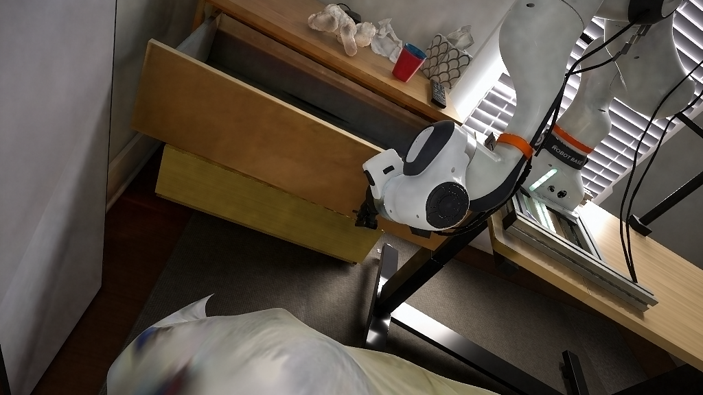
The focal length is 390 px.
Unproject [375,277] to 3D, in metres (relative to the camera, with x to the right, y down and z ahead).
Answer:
(0.099, 0.333, 1.612)

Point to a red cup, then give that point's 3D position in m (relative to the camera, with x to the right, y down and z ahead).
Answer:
(405, 69), at (0.161, -0.382, 1.155)

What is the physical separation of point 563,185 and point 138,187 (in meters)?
1.348

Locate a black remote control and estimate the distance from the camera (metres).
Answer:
[440, 100], 1.166 metres

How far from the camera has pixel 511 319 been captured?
1.866m

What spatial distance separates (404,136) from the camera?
1319 millimetres

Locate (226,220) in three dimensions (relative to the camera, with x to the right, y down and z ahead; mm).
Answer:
(-466, 86, 1445)

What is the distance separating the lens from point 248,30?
43.37 inches

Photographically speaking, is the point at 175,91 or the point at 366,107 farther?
the point at 366,107

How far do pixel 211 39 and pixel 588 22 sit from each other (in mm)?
924

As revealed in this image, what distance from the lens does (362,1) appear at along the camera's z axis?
1.443 metres

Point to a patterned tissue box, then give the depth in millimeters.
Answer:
(451, 57), 1323 millimeters

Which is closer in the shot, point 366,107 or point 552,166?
point 552,166

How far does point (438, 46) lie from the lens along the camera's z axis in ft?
4.408

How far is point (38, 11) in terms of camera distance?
1.509ft

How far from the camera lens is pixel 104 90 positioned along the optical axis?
69.0 centimetres

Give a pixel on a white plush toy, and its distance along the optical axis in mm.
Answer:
[362,31], 1101 mm

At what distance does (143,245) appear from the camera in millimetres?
1212

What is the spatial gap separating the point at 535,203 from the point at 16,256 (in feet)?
3.383

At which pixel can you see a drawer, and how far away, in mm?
(258, 124), 825 mm

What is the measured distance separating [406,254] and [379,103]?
0.840m

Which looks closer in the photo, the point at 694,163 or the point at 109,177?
the point at 109,177
